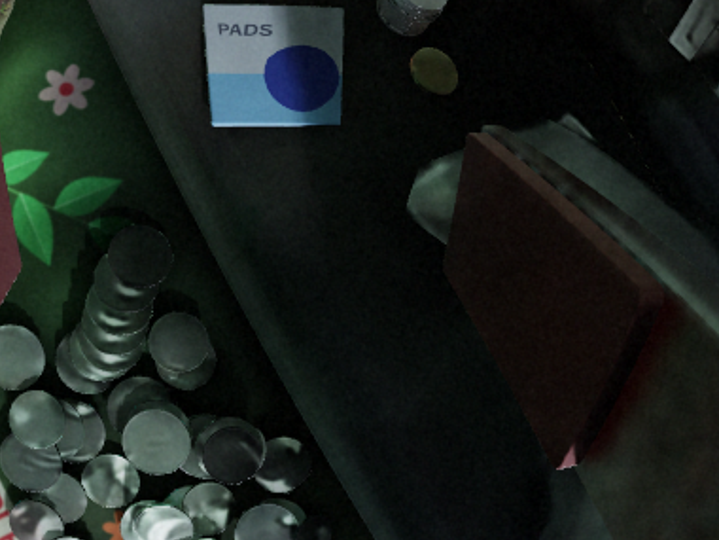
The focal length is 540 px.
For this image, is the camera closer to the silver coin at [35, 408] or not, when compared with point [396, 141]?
yep
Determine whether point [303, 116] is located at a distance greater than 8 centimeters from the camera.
yep
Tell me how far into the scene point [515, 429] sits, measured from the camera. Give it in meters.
Its depth is about 0.214 meters.
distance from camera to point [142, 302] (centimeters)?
Depth: 18.8 centimeters.
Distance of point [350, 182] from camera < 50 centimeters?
yep
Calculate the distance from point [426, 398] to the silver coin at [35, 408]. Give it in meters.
~0.143 meters
